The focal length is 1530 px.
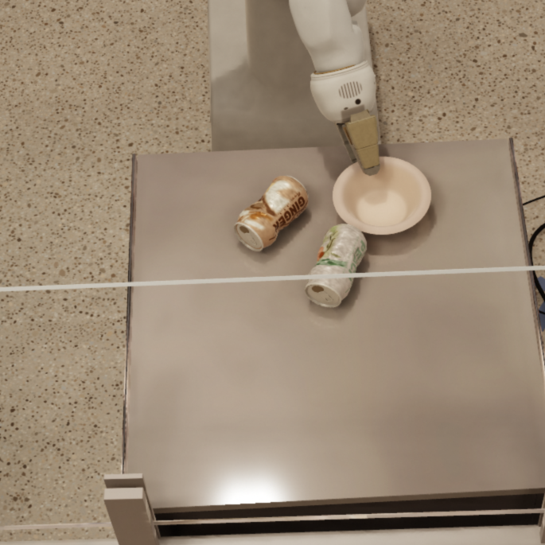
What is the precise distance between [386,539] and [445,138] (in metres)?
1.528

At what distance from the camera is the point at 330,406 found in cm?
211.3

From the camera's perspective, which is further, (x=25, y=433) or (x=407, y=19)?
(x=407, y=19)

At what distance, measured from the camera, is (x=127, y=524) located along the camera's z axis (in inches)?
78.09

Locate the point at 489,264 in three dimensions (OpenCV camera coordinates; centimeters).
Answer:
(31.7, -1.2, 223.2)

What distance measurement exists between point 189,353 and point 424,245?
38.5 cm

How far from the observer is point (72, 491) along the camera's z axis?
2.967m

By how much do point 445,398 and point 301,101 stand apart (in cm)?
120.7

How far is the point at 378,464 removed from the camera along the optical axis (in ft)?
6.751

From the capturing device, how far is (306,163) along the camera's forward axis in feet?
7.738

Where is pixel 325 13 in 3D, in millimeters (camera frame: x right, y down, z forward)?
(76, -370, 2185)

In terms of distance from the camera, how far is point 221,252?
7.452 feet

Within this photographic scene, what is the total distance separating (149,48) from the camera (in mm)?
3621

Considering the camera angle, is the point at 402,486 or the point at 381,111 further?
the point at 381,111

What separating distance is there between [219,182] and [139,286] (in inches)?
8.71

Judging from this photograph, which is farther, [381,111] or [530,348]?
[381,111]

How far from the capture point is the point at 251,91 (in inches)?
126.09

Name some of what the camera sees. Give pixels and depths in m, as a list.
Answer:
- cream bowl (394,197): 2.310 m
- crushed brown can (267,223): 2.230 m
